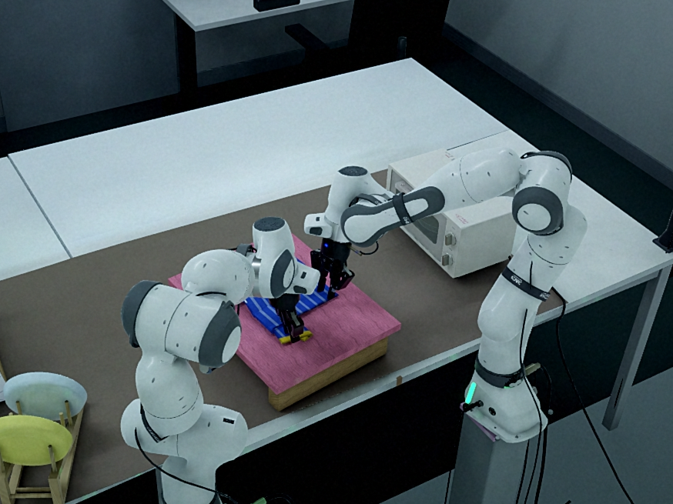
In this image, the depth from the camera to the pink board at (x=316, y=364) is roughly 2.2 m.
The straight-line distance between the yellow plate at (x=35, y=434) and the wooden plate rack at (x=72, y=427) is 0.2 m.
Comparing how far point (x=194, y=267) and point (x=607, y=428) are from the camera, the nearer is point (x=194, y=267).
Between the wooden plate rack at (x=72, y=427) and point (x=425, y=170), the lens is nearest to the wooden plate rack at (x=72, y=427).
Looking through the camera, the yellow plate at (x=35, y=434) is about 1.9 m away.
